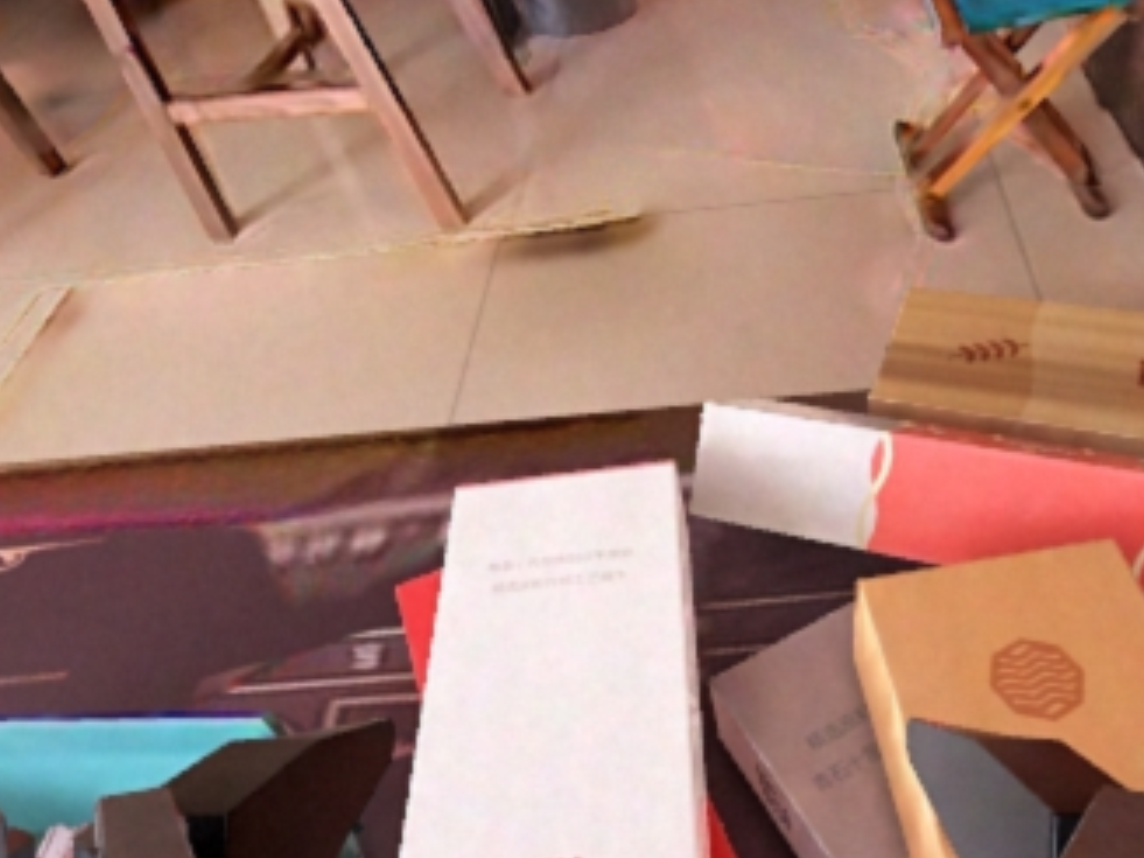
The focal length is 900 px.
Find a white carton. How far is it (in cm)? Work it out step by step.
Pixel: (561, 775)
Edges: (427, 682), (699, 686)
Apparent size = √((699 - 427)² + (686 - 682)²) = 272 px
Real size ≈ 9.2 cm
Distance = focal length × real size / apparent size = 900 × 9.2 / 272 = 30.4 cm
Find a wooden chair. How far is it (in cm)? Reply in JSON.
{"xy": [372, 92], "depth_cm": 138.9}
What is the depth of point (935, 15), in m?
1.204
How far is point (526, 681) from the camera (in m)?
0.302
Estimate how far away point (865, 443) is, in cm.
35.2
